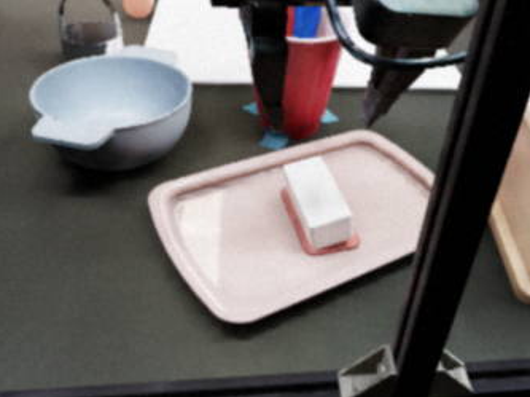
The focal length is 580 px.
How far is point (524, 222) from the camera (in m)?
0.420
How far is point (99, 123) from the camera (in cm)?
50.9
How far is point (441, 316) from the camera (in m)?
0.269
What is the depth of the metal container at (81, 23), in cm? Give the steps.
True size: about 6.2 cm
Edge pixels: (58, 28), (117, 16)
Size in the image = sqrt((117 - 58)^2 + (28 - 16)^2) = 60 px
Distance = focal length * true size / size in the image = 580 * 6.2 / 60 = 59.9 cm
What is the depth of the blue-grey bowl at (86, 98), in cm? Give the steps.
True size: about 13.0 cm
Edge pixels: (32, 132), (192, 90)
Size in the image = sqrt((192 - 32)^2 + (132 - 90)^2) = 165 px
Distance = focal length * true size / size in the image = 580 * 13.0 / 165 = 45.7 cm
